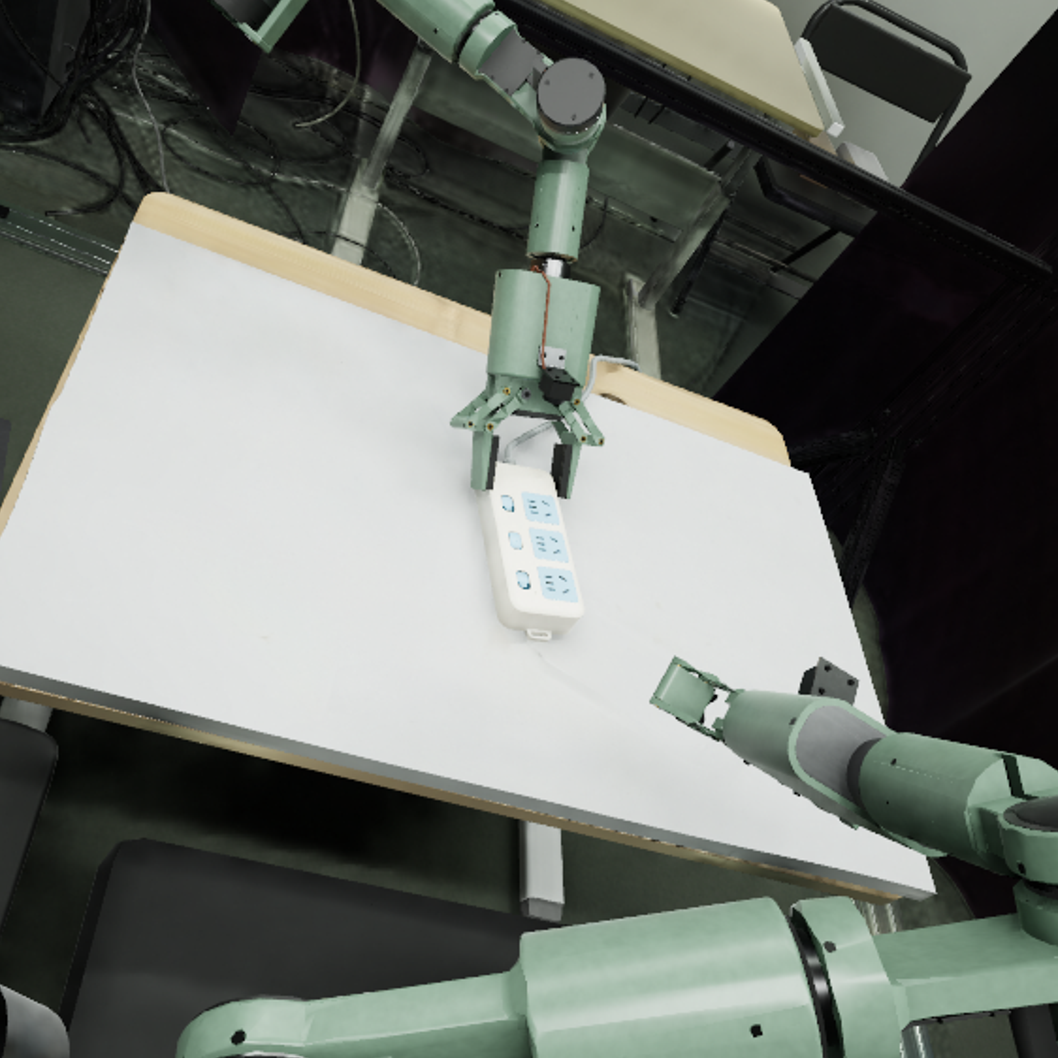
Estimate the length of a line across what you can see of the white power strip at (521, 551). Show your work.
Real size ≈ 7.6 cm
Edge pixels: (488, 559), (568, 540)
Size in the image = √((568 − 488)² + (559 − 540)²) = 82 px
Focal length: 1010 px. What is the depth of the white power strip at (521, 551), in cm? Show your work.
Depth = focal length × real size ÷ size in the image = 1010 × 7.6 ÷ 82 = 93.6 cm
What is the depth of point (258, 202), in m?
2.22
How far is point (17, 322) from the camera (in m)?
1.71
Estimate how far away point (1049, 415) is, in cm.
188.6
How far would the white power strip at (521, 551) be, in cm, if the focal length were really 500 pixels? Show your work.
Depth = focal length × real size ÷ size in the image = 500 × 7.6 ÷ 82 = 46.3 cm
